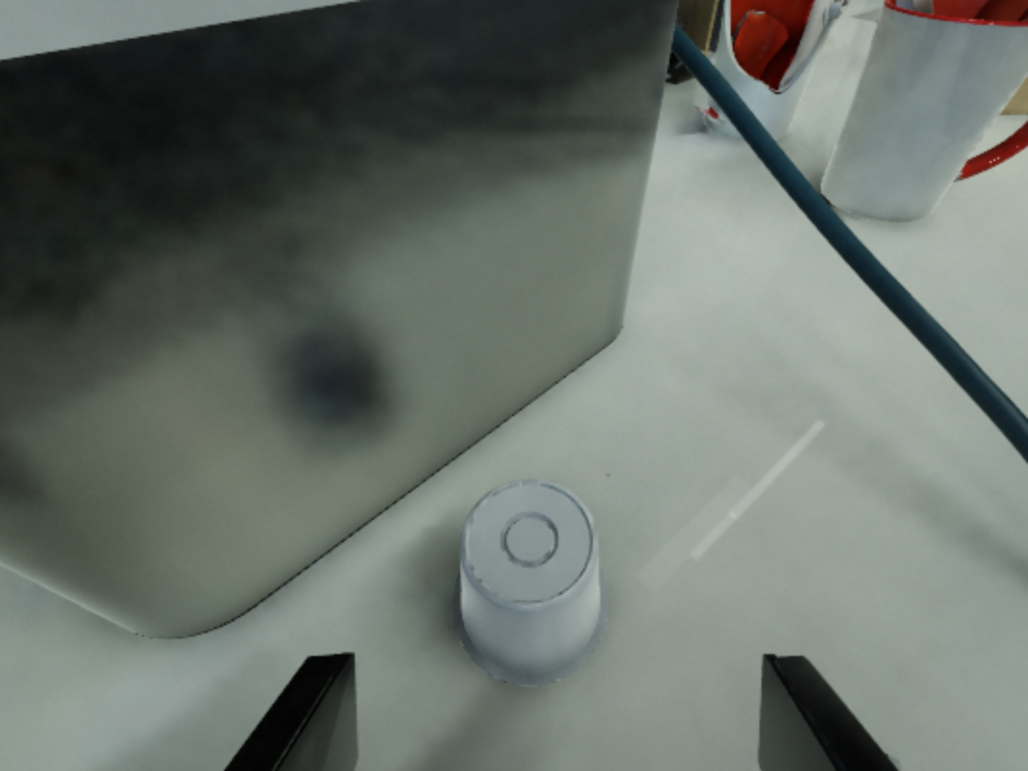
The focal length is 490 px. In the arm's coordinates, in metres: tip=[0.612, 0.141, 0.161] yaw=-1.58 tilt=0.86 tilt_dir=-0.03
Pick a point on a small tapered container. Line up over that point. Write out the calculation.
Small tapered container: at (520, 559)
Going straight down, the gripper lands at: (546, 731)
Error right in the picture ~ -0.007 m
Error up in the picture ~ 0.031 m
Picture right, in the arm's axes = (cos(yaw), sin(yaw)) = (cos(-1.58), sin(-1.58)) = (-0.009, -1.000)
Picture up, in the arm's axes = (-sin(yaw), cos(yaw)) = (1.000, -0.009)
Move = error right * picture right + error up * picture up = -0.007 * (-0.009, -1.000) + 0.031 * (1.000, -0.009) = (0.031, 0.007) m
Goal = tip + move = (0.612, 0.141) + (0.031, 0.007) = (0.643, 0.148) m
Distance to move = sqrt(0.031**2 + 0.007**2) = 0.032 m
Lined up before moving (within 0.02 m)? 0.032 >= 0.02, so no
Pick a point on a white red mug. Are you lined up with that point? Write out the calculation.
White red mug: at (906, 140)
Going straight down, the gripper lands at: (546, 731)
Error right in the picture ~ 0.218 m
Error up in the picture ~ 0.286 m
Picture right, in the arm's axes = (cos(yaw), sin(yaw)) = (cos(-1.58), sin(-1.58)) = (-0.009, -1.000)
Picture up, in the arm's axes = (-sin(yaw), cos(yaw)) = (1.000, -0.009)
Move = error right * picture right + error up * picture up = 0.218 * (-0.009, -1.000) + 0.286 * (1.000, -0.009) = (0.284, -0.221) m
Goal = tip + move = (0.612, 0.141) + (0.284, -0.221) = (0.896, -0.080) m
Distance to move = sqrt(0.284**2 + (-0.221)**2) = 0.360 m
Lined up (within 0.02 m)? 0.360 >= 0.02, so no
